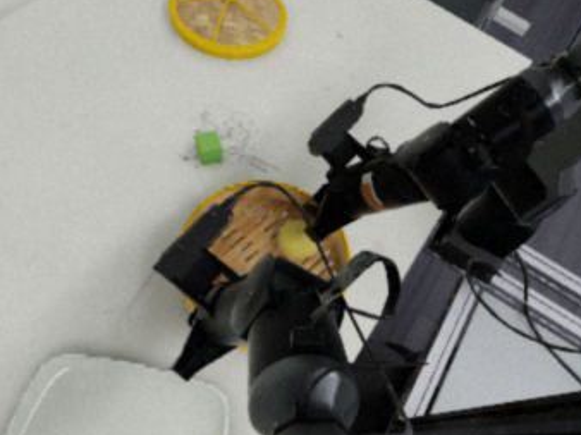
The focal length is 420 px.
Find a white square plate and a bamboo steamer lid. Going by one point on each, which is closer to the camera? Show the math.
White square plate: pixel (136, 427), depth ~ 48.3 cm
Bamboo steamer lid: pixel (220, 9), depth ~ 74.1 cm
Comparison: 48.3 < 74.1
Closer: white square plate
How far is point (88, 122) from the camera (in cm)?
64.4
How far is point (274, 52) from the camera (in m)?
0.770
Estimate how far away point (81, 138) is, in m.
0.632
